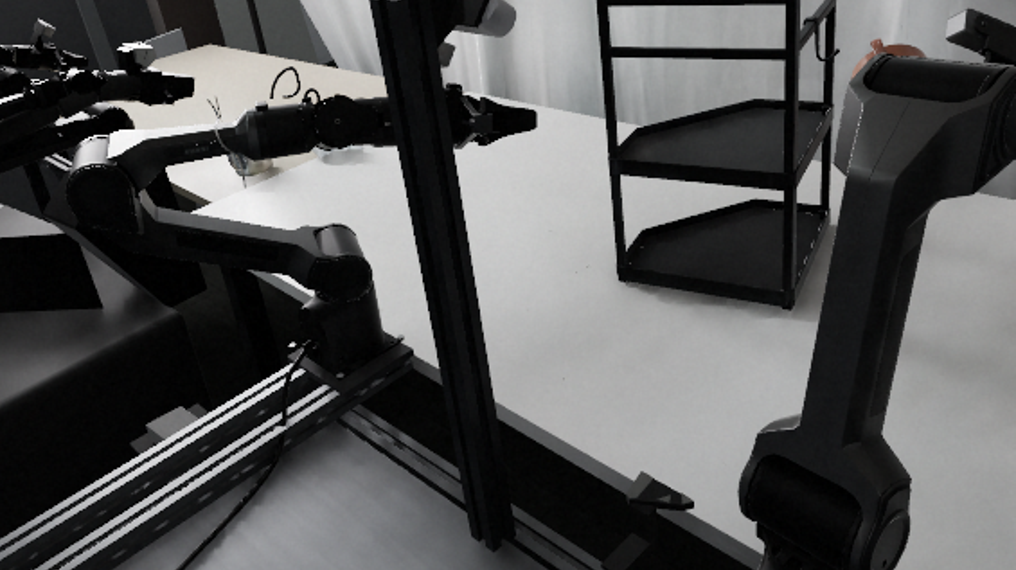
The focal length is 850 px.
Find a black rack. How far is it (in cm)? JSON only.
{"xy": [757, 150], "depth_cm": 104.9}
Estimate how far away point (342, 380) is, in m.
1.016
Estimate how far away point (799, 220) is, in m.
1.184
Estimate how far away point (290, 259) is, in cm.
97.6
